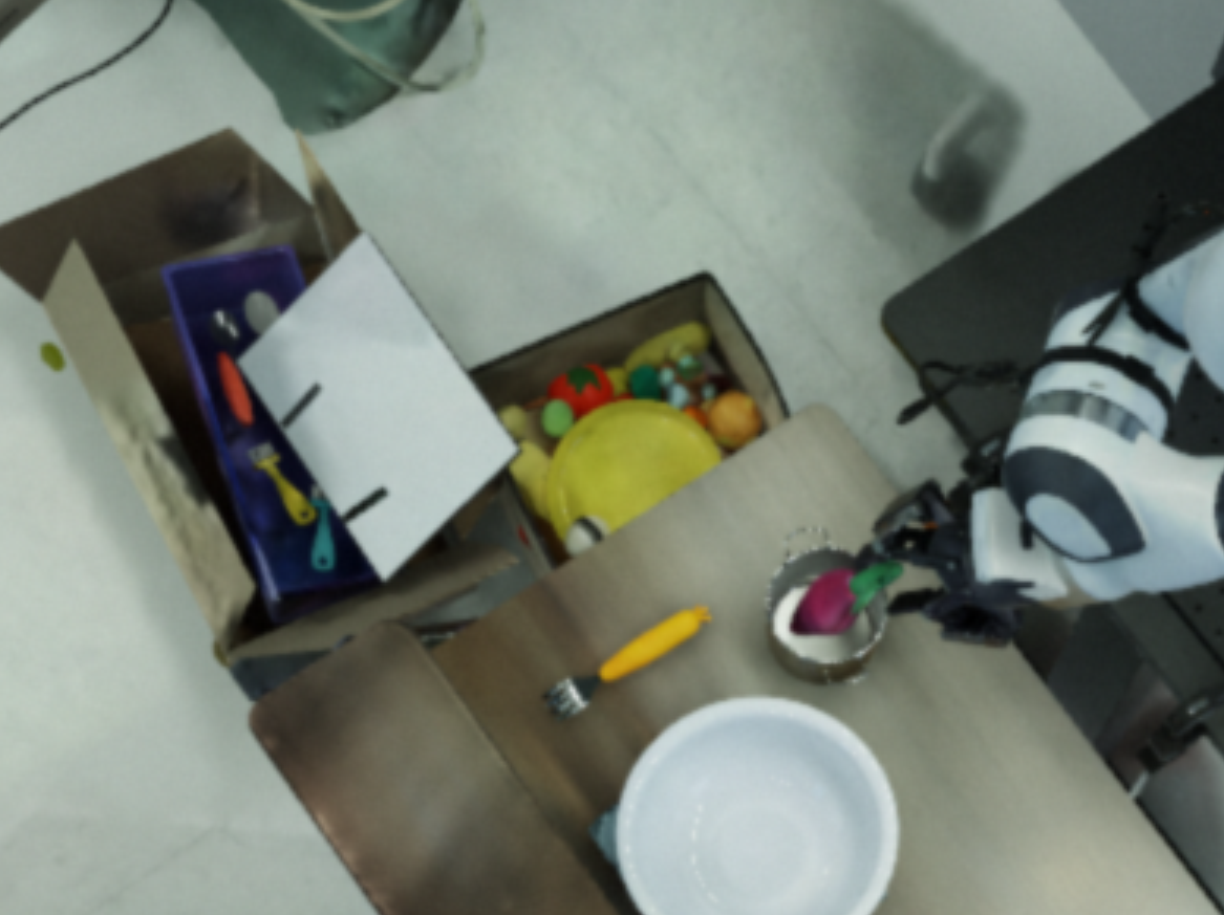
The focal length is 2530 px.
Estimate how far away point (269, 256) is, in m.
2.602
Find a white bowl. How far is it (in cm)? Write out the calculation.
Pixel: (703, 819)
Edge pixels: (617, 834), (895, 834)
Span in the image = 895 - 617 = 278 px
Physical span ≈ 20.7 cm
Depth = focal length × physical span / span in the image = 2530 × 20.7 / 278 = 188.4 cm
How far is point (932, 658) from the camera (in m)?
2.018
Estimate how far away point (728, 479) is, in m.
2.042
